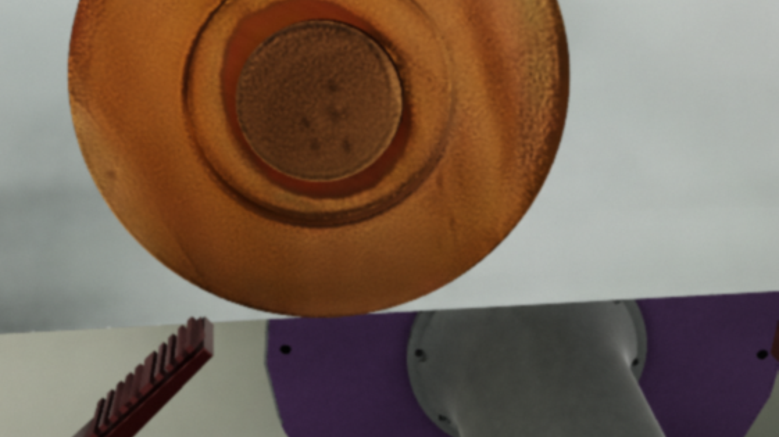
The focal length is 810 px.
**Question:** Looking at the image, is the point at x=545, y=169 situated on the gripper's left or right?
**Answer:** right

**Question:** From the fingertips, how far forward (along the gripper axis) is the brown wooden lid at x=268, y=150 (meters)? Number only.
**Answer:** 0.053

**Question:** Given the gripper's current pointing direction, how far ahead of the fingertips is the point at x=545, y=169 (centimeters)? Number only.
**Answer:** 5.5

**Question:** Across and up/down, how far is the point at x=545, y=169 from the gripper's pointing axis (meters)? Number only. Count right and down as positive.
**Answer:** [0.037, 0.013]

